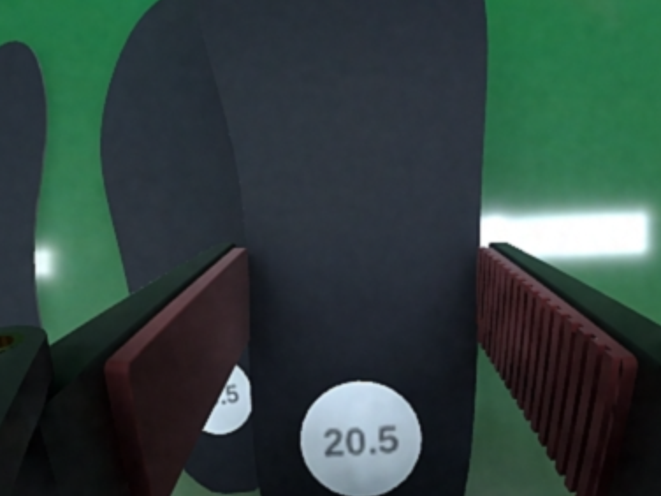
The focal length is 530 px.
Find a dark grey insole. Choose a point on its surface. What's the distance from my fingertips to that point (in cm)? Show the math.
Where the fingertips would meet: at (362, 289), depth ~ 12.4 cm
Dark grey insole: at (366, 227), depth ~ 12.1 cm
Forward = object depth - fingertip depth = 12.1 - 12.4 = -0.3 cm
Right of the fingertips ~ 0.1 cm
Down from the fingertips ~ -1.4 cm
Straight-line distance = sqrt(forward**2 + right**2 + down**2) = sqrt((-0.3)**2 + 0.1**2 + (-1.4)**2) = 1.4 cm
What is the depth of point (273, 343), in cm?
12.2
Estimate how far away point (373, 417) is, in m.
0.12
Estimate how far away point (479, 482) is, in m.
0.19
